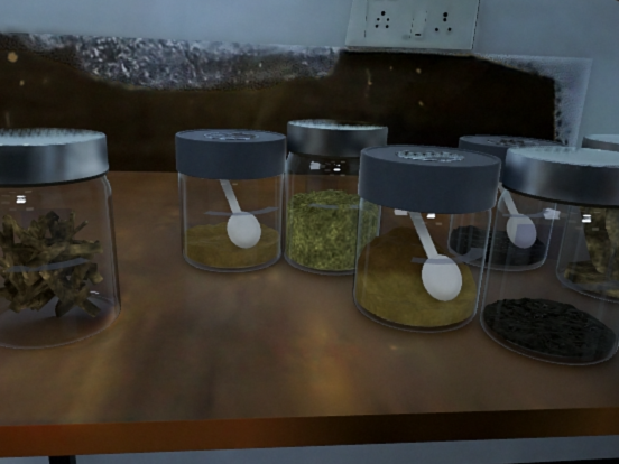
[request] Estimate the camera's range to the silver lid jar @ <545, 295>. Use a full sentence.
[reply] The z-distance from the camera to the silver lid jar @ <545, 295> is 29.5 centimetres.
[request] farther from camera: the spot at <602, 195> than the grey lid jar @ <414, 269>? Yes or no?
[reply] No
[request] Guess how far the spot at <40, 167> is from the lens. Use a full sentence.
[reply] The spot at <40, 167> appears at a camera distance of 27.2 centimetres.
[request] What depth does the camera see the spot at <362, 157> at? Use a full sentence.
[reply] The spot at <362, 157> lies at roughly 33.7 centimetres from the camera.
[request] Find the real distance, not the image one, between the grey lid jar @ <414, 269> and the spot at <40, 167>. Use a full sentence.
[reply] From the grey lid jar @ <414, 269> to the spot at <40, 167> it is 21.5 centimetres.
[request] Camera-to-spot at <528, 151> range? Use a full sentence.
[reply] The z-distance from the camera to the spot at <528, 151> is 30.8 centimetres.
